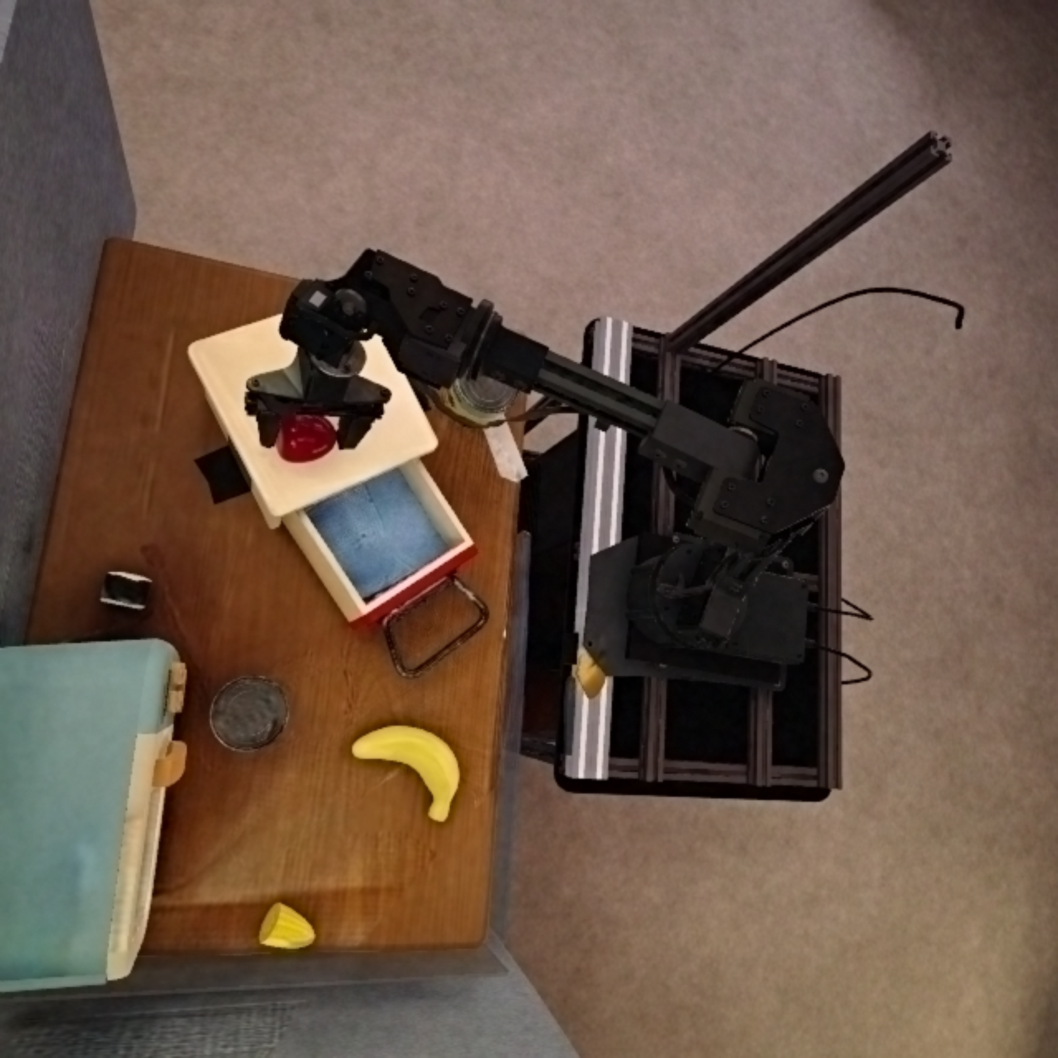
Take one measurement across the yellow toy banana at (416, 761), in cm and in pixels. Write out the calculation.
Physical size ≈ 8.8 cm
Endpoints: (377, 730), (454, 793)
Size in pixels = sqrt((454 - 377)^2 + (793 - 730)^2) = 99 px
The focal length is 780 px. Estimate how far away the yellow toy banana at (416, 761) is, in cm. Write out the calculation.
Distance from the camera = focal length * physical size / size in pixels = 780 * 8.8 / 99 = 69.3 cm
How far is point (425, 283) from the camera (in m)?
0.459
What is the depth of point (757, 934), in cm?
152.0
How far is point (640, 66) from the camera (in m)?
1.782
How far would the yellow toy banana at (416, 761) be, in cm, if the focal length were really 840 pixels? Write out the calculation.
Distance from the camera = focal length * physical size / size in pixels = 840 * 8.8 / 99 = 74.7 cm
